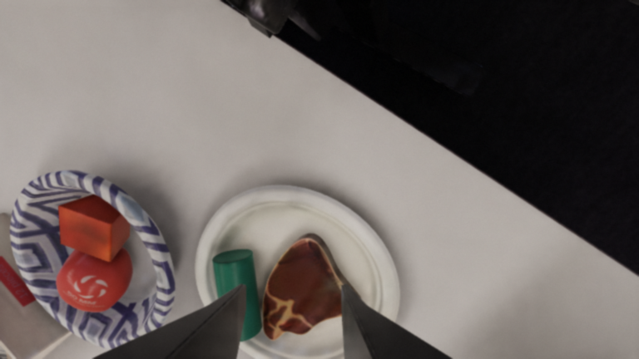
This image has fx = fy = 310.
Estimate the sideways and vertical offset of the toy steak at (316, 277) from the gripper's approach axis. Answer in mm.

9 millimetres to the right, 13 millimetres down

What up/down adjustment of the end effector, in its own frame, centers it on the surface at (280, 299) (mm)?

32 millimetres down

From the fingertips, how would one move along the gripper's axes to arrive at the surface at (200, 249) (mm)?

78 millimetres to the left, 5 millimetres up, 95 millimetres forward

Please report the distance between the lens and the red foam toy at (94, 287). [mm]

232 millimetres

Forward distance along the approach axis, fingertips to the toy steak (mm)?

84 millimetres

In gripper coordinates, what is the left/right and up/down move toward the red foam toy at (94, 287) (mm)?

160 millimetres to the left, 25 millimetres down

